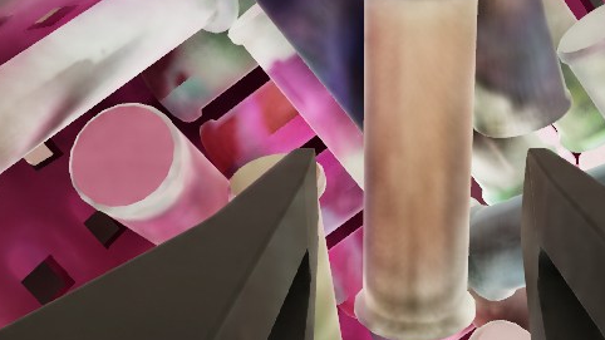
Q: How far away does the white cylinder at (69,73) sit from the point where this was shot?
Options: 14.0 centimetres | 8.2 centimetres
A: 14.0 centimetres
Q: What is the remaining forward travel for the fingers to reach the spot at (52,148)?
Options: 3.8 centimetres | 1.7 centimetres
A: 3.8 centimetres
Q: sideways and vertical correction to aim the gripper at the white cylinder at (69,73)?
Options: right 5.1 centimetres, then up 0.9 centimetres | left 5.1 centimetres, then up 0.9 centimetres
A: left 5.1 centimetres, then up 0.9 centimetres
Q: Based on this wrist cam shot, is the spot at (52,148) left of where the TCP is now?
Options: Yes | No
A: Yes
